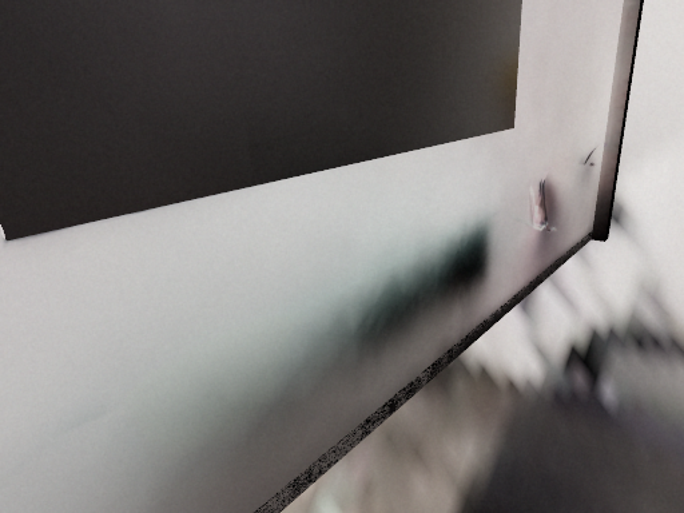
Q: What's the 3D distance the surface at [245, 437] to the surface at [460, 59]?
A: 55.7 inches
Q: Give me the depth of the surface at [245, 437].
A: 46.2 inches
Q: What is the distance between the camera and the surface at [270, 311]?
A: 45.3 inches
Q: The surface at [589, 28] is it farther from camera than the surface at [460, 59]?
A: yes
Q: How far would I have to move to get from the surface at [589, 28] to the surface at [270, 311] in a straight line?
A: 104.2 inches
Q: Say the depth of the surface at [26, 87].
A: 25.0 inches
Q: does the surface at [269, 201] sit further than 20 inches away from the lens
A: yes
